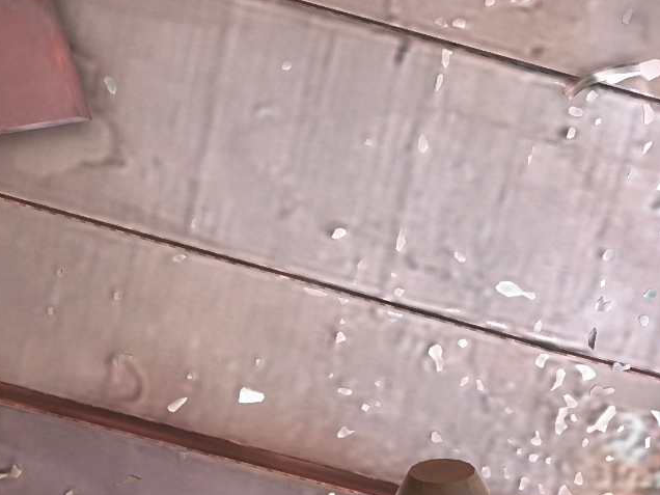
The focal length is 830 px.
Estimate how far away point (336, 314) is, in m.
0.288
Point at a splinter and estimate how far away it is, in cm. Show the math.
Location: (593, 75)
Edge pixels: (563, 93), (637, 62)
Span in the image = sqrt((637 - 563)^2 + (93 - 62)^2) = 80 px
True span ≈ 2.6 cm
Depth = focal length * true span / span in the image = 830 * 2.6 / 80 = 27.0 cm
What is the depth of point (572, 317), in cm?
28.5
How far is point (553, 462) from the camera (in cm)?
29.4
